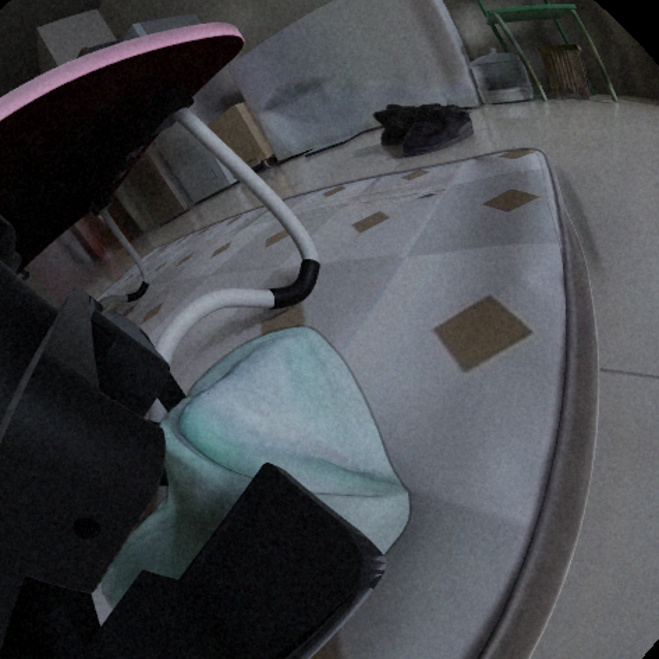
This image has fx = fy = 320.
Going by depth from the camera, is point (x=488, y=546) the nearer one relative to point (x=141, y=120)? yes
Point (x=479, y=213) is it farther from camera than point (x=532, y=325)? yes
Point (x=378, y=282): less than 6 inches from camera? no
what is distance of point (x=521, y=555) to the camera 2.8 inches.
